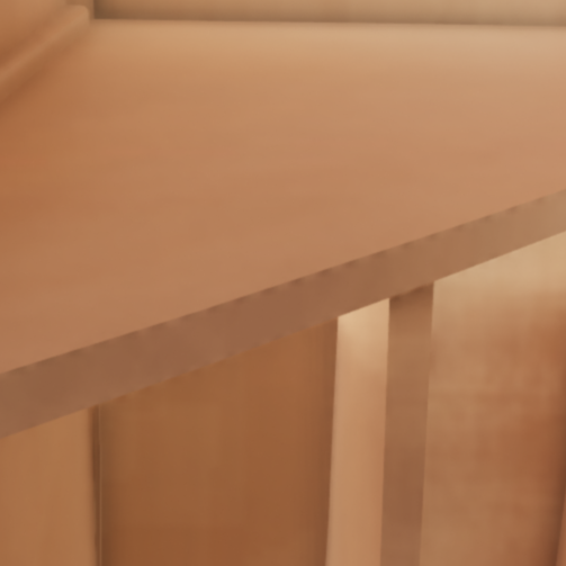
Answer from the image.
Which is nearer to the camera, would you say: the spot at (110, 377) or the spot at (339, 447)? The spot at (110, 377).
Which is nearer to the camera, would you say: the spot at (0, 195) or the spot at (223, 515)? The spot at (0, 195).
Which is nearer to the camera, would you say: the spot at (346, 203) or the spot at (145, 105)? The spot at (346, 203).
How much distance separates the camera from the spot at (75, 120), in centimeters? 7.8 centimetres.
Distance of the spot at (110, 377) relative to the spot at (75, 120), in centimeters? 3.6 centimetres.
